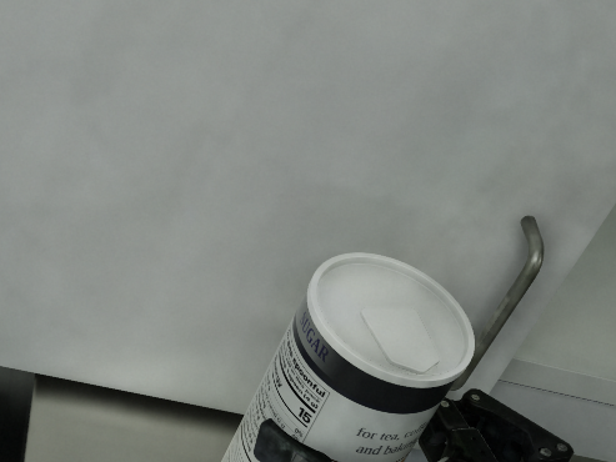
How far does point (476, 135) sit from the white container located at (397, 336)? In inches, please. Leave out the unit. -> 4.7
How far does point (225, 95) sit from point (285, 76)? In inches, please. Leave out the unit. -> 1.1
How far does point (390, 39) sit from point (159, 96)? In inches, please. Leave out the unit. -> 4.2
